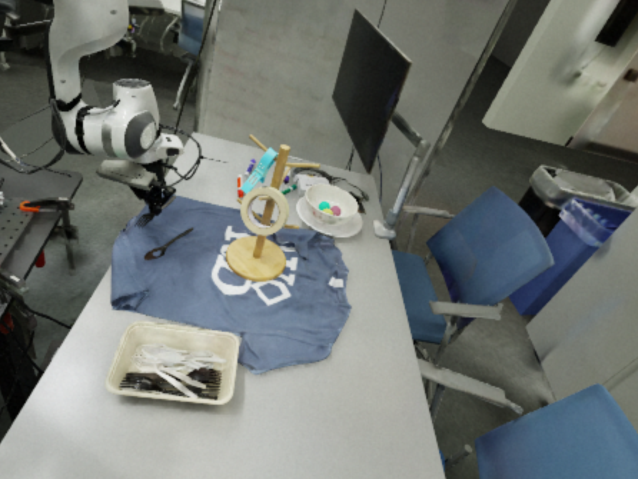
- Is it the case that the beige tray at x=223, y=342 is closer to the camera than the wooden stand at x=246, y=259? (yes/no)
- Yes.
- If I'm looking through this camera, how far away is the white bowl at x=341, y=198? Give it in m. Reply in plain English.
- I'd estimate 1.33 m.
- Guess how far the blue chair at x=495, y=239 is from the lens. Give it in m. Reply in plain English.
- Roughly 1.48 m.
